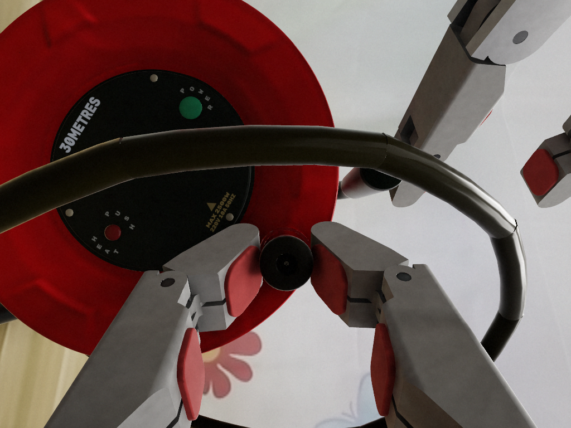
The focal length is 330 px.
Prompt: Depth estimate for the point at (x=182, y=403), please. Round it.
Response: approximately 11 cm

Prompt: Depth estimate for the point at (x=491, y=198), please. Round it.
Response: approximately 7 cm

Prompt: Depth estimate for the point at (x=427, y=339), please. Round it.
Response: approximately 11 cm

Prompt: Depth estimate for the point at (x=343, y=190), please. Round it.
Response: approximately 30 cm

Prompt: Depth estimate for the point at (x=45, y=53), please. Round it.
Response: approximately 20 cm

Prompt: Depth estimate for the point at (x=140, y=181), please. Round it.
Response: approximately 21 cm

